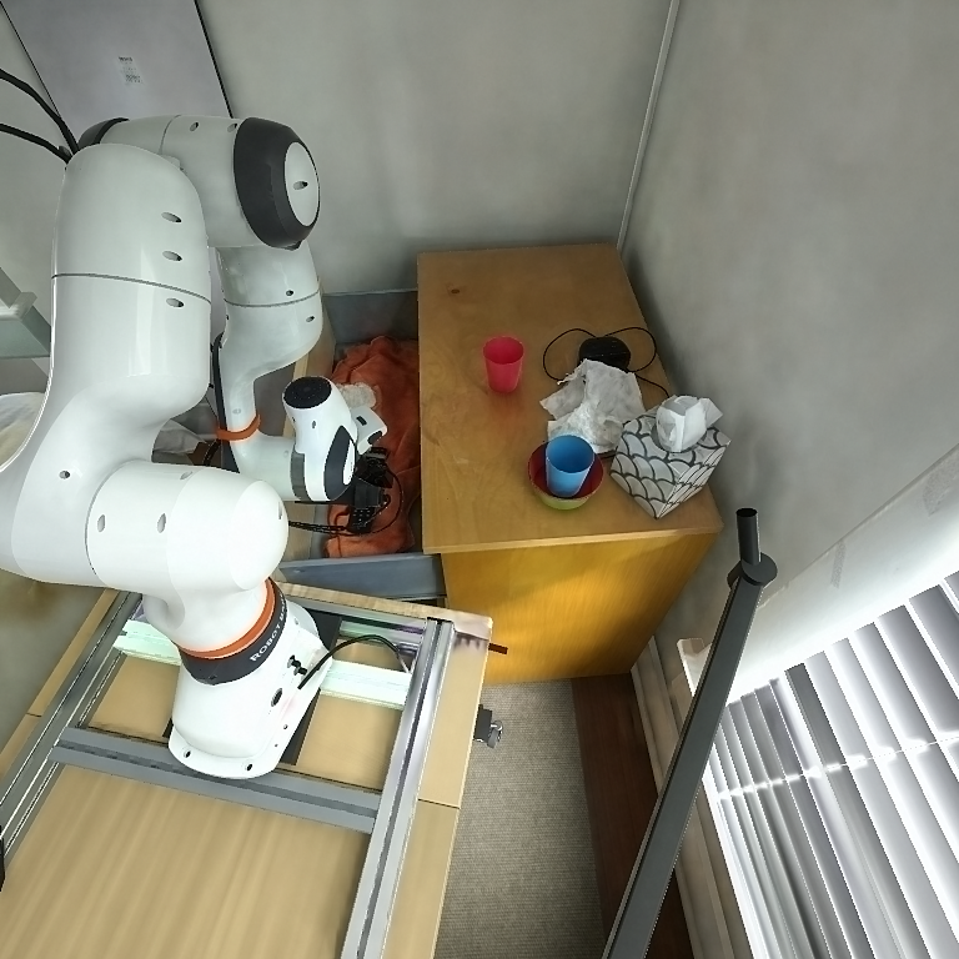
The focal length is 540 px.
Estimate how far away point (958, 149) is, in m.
0.467
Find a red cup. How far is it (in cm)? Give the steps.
Pixel: (500, 351)
Endpoints: (503, 336), (503, 393)
Size in pixels = 393 − 336 = 57 px
Physical size ≈ 10.6 cm
Depth = focal length × physical size / size in pixels = 540 × 10.6 / 57 = 100.4 cm
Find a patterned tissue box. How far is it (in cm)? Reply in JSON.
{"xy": [678, 432], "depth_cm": 75.3}
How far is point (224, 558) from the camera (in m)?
0.411
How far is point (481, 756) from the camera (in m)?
1.337
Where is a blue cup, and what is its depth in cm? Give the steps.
Pixel: (575, 455)
Endpoints: (570, 434), (570, 496)
Size in pixels = 496 − 434 = 62 px
Physical size ≈ 10.1 cm
Depth = focal length × physical size / size in pixels = 540 × 10.1 / 62 = 88.0 cm
